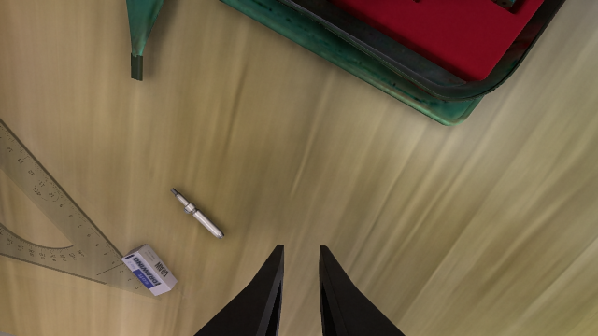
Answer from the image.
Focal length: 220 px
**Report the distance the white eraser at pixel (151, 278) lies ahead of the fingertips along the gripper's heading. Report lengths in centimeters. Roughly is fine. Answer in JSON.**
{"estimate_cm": 5}

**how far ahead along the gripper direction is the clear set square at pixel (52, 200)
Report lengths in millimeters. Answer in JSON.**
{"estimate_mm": 62}

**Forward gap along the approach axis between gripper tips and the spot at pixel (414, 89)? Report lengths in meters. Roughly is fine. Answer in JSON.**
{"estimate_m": 0.05}

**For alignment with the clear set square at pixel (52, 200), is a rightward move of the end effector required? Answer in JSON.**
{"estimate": false}

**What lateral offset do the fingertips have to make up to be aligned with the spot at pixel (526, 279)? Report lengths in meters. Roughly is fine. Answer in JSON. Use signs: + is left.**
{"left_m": -0.17}

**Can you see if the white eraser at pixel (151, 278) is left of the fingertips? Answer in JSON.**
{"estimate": true}

